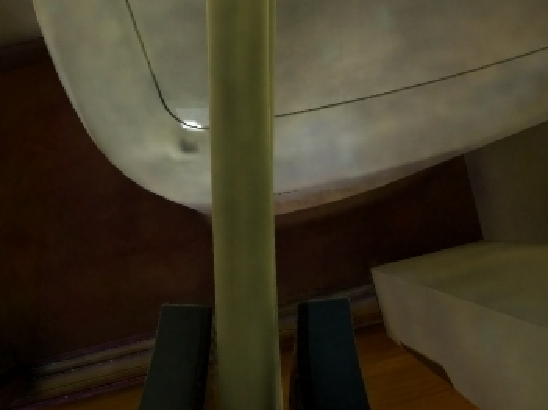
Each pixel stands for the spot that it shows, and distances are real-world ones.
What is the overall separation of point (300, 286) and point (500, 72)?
687mm

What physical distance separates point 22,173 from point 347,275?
1.895ft

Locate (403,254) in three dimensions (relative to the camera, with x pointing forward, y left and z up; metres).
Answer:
(1.003, -0.221, -0.086)

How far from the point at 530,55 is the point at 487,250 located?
0.558 metres

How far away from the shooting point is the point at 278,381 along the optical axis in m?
0.123

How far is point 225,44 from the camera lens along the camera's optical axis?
5.9 cm

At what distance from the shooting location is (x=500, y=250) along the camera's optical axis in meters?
0.825

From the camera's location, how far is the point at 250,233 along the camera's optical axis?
0.192 feet

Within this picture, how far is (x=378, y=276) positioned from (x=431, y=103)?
61.8 centimetres

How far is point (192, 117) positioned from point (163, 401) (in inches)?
11.23

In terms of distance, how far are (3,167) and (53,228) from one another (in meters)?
0.133

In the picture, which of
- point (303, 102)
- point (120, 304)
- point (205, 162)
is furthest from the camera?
point (120, 304)

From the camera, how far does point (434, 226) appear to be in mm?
1007

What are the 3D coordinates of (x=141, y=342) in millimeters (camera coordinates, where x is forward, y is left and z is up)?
(972, 224, -232)

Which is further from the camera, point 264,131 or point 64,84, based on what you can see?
point 64,84

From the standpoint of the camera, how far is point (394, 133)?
0.365 meters

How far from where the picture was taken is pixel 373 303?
0.993 meters

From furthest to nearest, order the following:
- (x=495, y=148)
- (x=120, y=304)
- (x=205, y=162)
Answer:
(x=120, y=304)
(x=495, y=148)
(x=205, y=162)

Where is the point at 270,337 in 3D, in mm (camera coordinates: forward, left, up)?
(62, 0, -14)

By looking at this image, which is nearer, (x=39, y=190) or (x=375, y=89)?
(x=375, y=89)

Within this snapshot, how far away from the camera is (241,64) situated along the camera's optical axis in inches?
2.30

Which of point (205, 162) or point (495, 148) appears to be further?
point (495, 148)

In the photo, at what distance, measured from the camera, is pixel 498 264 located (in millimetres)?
707
